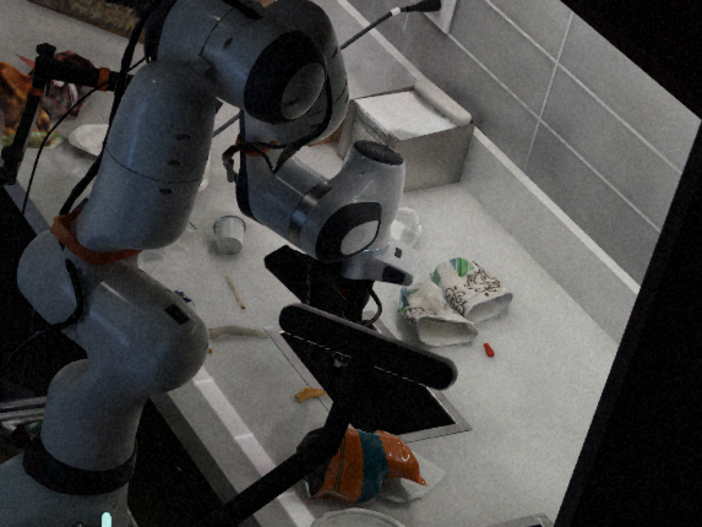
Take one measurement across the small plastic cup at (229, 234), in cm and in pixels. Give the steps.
Actual size: about 5.9 cm
Edge pixels: (229, 215), (229, 254)
Apparent size = 254 - 215 = 39 px
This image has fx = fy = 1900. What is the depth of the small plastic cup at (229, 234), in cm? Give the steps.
Depth = focal length * actual size / apparent size = 1900 * 5.9 / 39 = 287.4 cm
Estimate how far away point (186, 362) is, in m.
2.081
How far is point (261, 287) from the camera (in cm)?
284.2
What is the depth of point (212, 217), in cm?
296.7
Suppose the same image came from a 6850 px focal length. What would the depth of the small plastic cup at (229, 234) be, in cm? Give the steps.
Depth = focal length * actual size / apparent size = 6850 * 5.9 / 39 = 1036.3 cm
